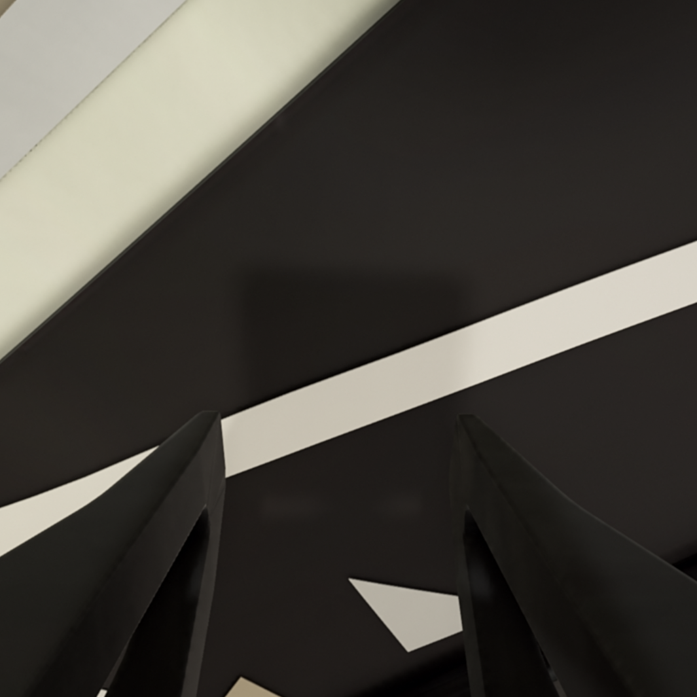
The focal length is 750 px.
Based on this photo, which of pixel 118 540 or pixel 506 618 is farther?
pixel 506 618

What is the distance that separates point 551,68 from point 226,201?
0.194 ft

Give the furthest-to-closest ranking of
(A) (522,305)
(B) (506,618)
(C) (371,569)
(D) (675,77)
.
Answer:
(C) (371,569) > (A) (522,305) > (D) (675,77) > (B) (506,618)

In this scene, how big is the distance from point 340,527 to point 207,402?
0.047 metres

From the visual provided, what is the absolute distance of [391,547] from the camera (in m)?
0.183

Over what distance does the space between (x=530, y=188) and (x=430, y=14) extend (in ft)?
0.117

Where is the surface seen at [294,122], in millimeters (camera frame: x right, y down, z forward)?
(-9, -37, 124)

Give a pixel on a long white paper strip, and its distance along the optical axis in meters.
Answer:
(405, 372), 0.153 meters

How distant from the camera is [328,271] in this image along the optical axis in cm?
14.0

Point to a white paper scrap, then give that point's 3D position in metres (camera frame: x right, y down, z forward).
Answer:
[432,616], at (0.022, 0.070, 0.197)

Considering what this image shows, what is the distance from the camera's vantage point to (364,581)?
0.187 metres

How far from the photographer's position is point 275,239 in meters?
0.135

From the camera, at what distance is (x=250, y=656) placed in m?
0.200

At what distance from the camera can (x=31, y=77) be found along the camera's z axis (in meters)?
0.114

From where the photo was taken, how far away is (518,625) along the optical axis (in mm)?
99

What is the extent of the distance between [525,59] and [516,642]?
90 mm

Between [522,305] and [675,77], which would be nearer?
[675,77]

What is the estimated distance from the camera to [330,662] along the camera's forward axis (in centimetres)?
20.5

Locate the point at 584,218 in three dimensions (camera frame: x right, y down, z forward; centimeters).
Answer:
(4.4, -2.4, 13.9)
